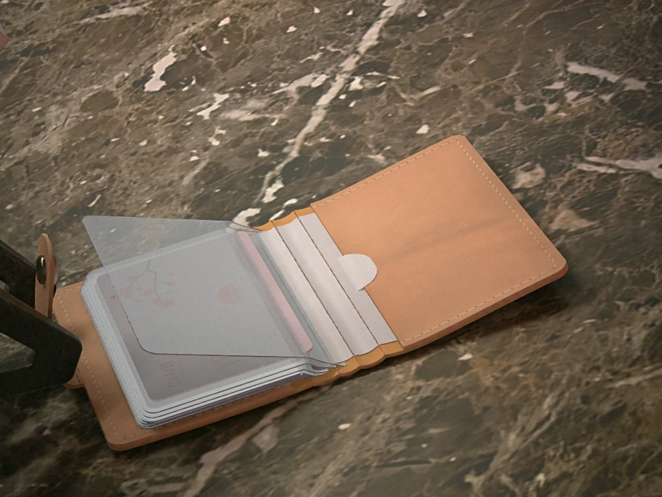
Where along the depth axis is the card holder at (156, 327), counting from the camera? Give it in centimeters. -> Roughly 77.1 centimeters.
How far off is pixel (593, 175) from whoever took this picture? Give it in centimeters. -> Close to 85.1 centimeters.
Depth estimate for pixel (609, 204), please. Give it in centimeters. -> 83.2 centimeters.
